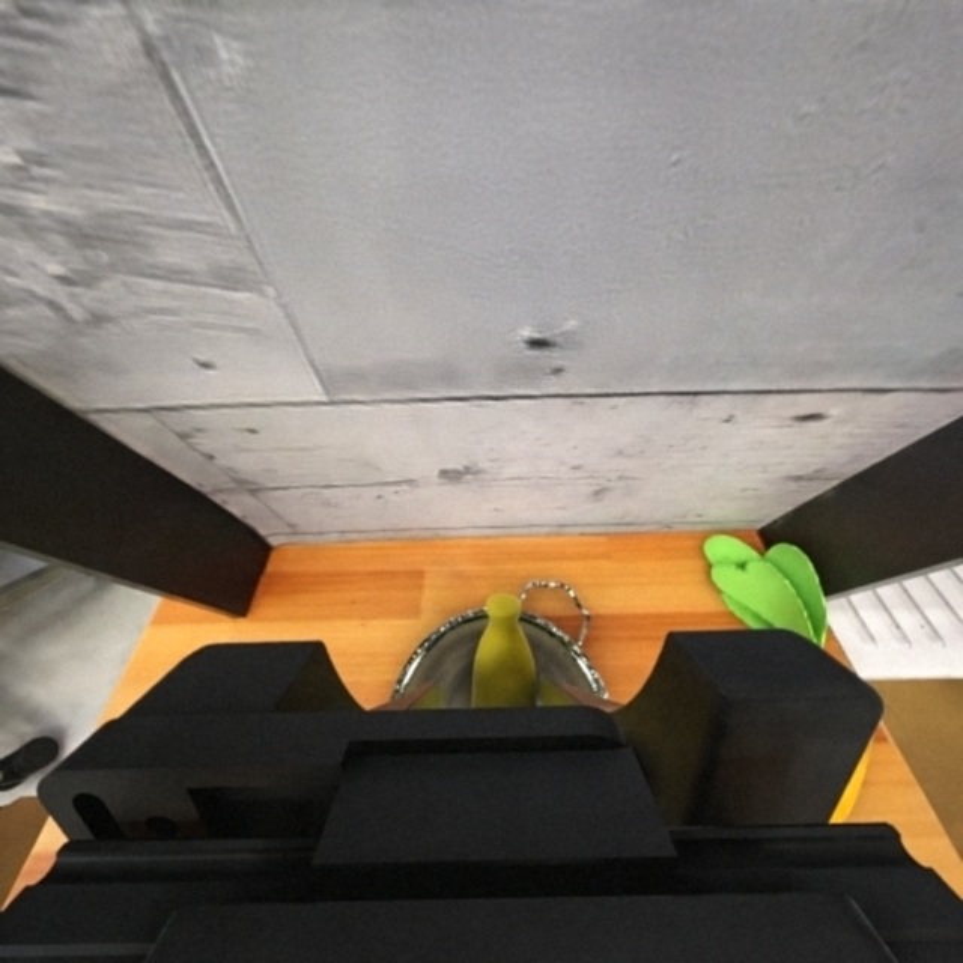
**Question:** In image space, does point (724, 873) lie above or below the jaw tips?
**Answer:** below

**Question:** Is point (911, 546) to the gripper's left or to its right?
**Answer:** right

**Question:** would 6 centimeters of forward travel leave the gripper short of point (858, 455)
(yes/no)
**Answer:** no

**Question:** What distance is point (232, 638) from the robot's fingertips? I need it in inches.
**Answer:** 6.1 inches

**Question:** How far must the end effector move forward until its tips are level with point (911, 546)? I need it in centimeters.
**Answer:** 1.1 centimeters

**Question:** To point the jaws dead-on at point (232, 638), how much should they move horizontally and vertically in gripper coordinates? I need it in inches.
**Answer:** left: 5.9 inches; down: 0.4 inches

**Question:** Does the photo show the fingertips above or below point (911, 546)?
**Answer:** below

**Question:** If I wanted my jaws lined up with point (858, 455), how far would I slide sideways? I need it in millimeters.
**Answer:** right: 163 millimeters

